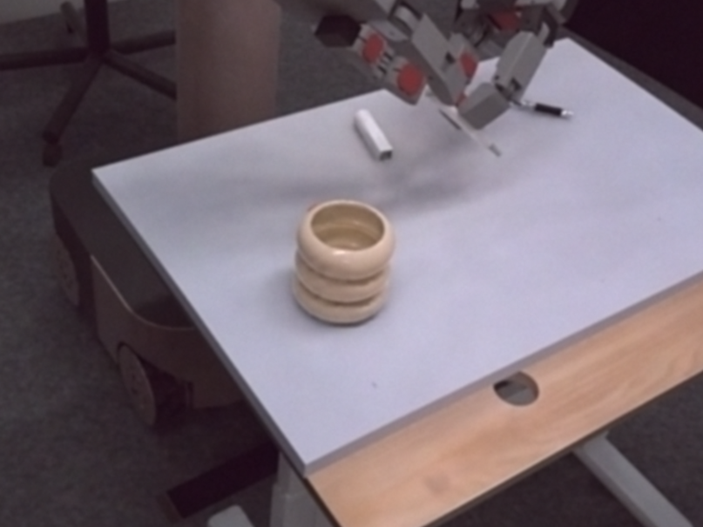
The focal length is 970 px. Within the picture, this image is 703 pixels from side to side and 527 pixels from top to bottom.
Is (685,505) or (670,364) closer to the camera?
(670,364)

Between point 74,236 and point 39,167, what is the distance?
1.845 ft

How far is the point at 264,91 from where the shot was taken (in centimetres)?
149.7

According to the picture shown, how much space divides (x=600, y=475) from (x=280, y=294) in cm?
84.1

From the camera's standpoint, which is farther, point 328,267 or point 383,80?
point 383,80

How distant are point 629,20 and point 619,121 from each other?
4.714 ft

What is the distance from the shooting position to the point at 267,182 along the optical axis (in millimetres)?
1205

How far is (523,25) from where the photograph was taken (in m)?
1.095

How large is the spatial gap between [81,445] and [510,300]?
0.867m

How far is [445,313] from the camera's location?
106.6 centimetres

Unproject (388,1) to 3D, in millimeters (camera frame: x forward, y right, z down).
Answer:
(917, 36, -250)

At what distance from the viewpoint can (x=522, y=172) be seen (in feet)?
4.174

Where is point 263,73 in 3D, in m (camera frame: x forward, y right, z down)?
(1.472, -0.134, -0.289)

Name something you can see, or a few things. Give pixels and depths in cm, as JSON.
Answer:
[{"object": "cream pen holder cup", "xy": [355, 281], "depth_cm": 99.5}]

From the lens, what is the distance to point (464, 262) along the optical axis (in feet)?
3.707

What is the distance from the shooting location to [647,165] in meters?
1.312

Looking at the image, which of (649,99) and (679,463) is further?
(679,463)

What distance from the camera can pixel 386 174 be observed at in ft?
4.070
